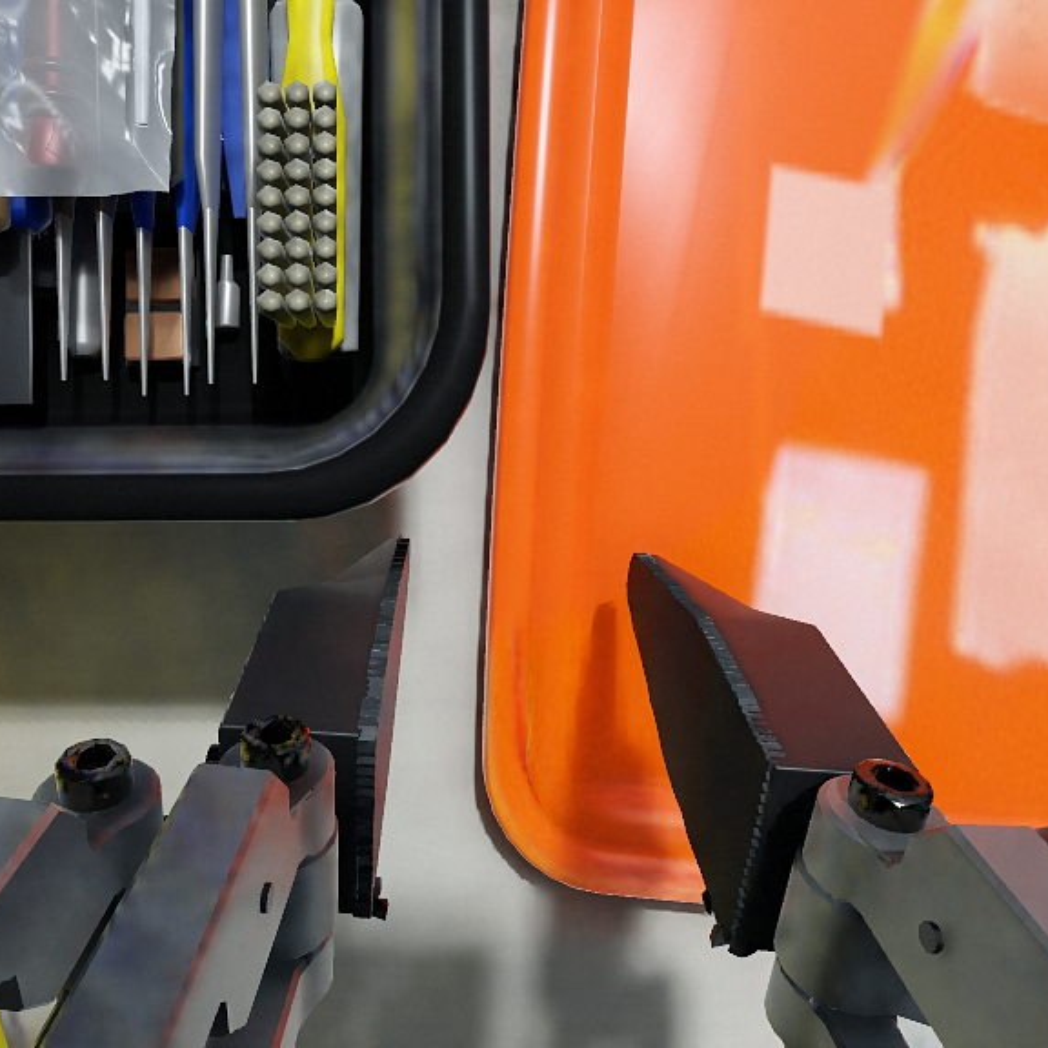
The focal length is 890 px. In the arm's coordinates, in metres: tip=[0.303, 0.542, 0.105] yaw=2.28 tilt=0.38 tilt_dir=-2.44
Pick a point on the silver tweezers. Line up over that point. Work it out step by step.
Silver tweezers: at (211, 46)
Spot straight below the gripper: (511, 560)
Offset right in the image: about -0.048 m
Offset up in the image: about 0.072 m
Image right, in the arm's axes = (cos(yaw), sin(yaw)) = (cos(2.28), sin(2.28)) = (-0.651, 0.759)
Image up, in the arm's axes = (-sin(yaw), cos(yaw)) = (-0.759, -0.651)
Move = offset right * image right + offset up * image up = -0.048 * (-0.651, 0.759) + 0.072 * (-0.759, -0.651) = (-0.023, -0.083) m
New position = tip + move = (0.303, 0.542) + (-0.023, -0.083) = (0.280, 0.459) m
Distance to move = sqrt((-0.023)^2 + (-0.083)^2) = 0.086 m
Already lined up (within 0.02 m)? 0.086 >= 0.02, so no
